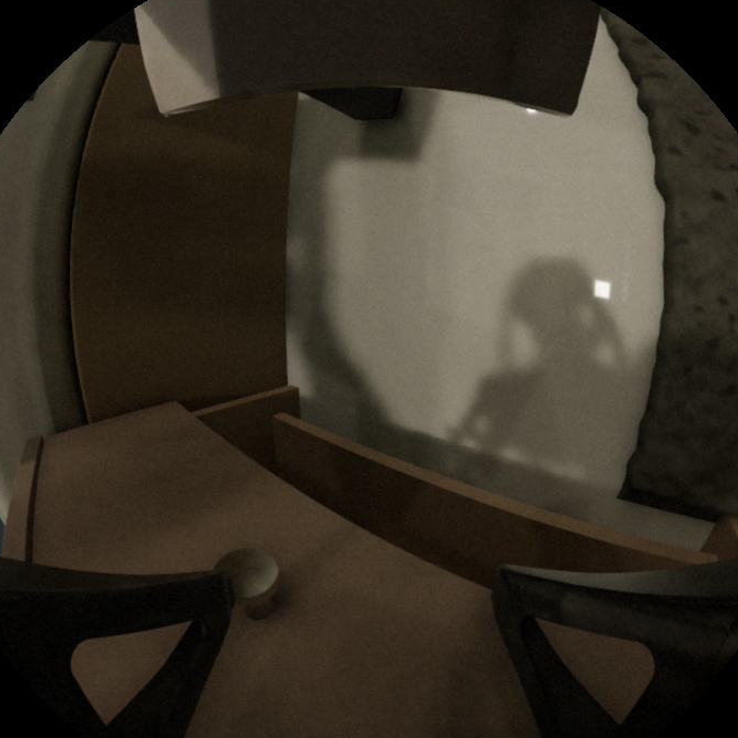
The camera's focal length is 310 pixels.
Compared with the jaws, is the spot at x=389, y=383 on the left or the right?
My answer: right.
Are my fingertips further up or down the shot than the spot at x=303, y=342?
The fingertips are further down in the shot.
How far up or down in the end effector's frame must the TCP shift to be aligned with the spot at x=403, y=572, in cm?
It's 1.5 centimetres down in the gripper's frame.
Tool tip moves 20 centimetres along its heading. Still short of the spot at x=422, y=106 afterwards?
nope
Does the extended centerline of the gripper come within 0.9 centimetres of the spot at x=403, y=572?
nope
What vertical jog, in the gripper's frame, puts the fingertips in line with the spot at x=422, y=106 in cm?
It's 34.8 centimetres up.
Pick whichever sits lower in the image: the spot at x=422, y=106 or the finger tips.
In the image, the finger tips appear lower than the spot at x=422, y=106.
